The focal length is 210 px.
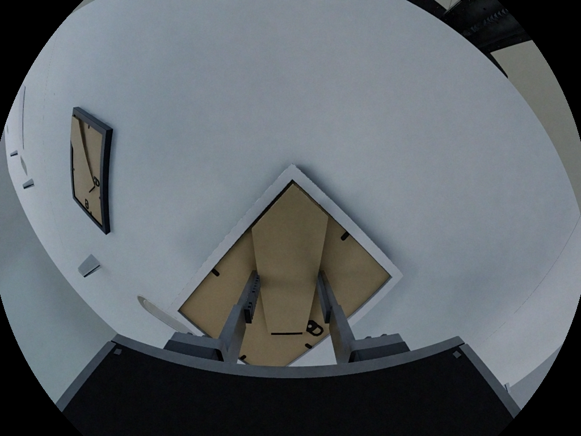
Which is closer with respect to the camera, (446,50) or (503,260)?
(446,50)

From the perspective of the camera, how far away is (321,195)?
168 millimetres

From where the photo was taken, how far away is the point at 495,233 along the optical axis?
15.9 centimetres

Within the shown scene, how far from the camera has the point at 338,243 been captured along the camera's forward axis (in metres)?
0.176

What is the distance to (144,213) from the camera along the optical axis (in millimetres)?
243

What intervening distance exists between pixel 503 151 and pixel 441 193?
0.094 metres

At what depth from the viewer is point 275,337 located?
0.187m

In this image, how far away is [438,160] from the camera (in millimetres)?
149

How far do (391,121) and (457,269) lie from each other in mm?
190

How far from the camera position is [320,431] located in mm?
35

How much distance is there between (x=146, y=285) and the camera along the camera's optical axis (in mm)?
326

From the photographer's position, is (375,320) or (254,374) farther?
(375,320)

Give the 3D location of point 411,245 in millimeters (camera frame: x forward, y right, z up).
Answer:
(189, 125, -29)

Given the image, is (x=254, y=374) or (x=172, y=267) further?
(x=172, y=267)

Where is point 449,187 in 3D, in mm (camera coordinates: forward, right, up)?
(156, 151, 29)

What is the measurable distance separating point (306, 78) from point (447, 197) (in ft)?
0.557

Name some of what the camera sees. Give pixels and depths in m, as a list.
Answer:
- tapered grey block (89, 266): 0.331 m

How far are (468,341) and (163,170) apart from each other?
0.575m
